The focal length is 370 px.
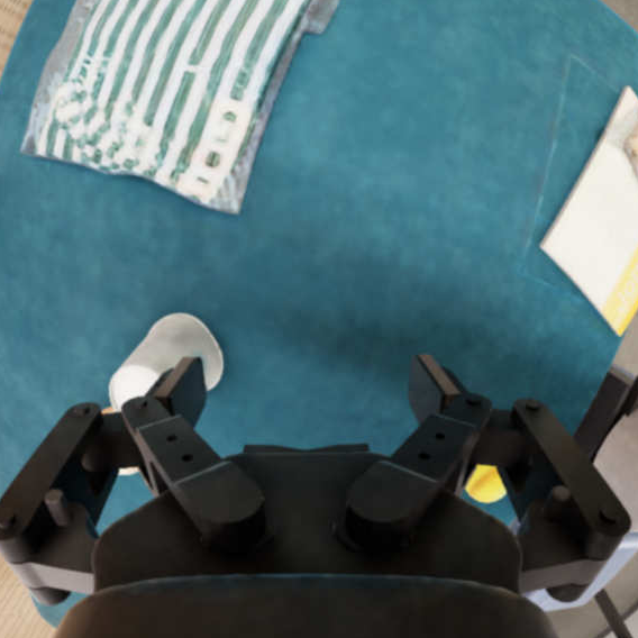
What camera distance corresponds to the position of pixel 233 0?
0.20 metres

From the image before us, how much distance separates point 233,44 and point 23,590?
140.4 cm

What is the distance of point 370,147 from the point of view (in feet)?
0.83

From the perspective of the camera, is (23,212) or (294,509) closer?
(294,509)

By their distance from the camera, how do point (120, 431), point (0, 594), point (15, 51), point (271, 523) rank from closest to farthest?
point (271, 523)
point (120, 431)
point (15, 51)
point (0, 594)

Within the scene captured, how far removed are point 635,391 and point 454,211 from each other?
0.31 metres

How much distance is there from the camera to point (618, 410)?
0.32 m

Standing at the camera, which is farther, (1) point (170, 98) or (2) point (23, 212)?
(2) point (23, 212)

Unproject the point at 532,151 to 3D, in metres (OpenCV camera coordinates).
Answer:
(0.180, -0.142, 0.251)

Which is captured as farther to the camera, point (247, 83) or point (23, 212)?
point (23, 212)

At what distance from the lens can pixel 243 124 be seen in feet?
0.75

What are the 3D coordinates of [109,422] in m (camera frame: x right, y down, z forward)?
(-0.064, 0.032, 0.097)

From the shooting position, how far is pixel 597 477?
6.3 centimetres

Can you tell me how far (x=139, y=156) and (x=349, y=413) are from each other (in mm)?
272

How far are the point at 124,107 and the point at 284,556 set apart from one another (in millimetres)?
299

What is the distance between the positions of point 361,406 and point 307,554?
0.26 m

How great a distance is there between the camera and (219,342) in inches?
11.59

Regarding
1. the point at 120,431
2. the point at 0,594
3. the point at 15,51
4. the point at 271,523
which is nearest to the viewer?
the point at 271,523

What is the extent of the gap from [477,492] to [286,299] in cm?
24.6

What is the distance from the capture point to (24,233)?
264 millimetres

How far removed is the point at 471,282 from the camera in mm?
282

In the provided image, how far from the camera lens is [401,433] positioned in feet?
1.05

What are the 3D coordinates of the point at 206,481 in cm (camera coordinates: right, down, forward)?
(-2.1, 3.0, 6.0)
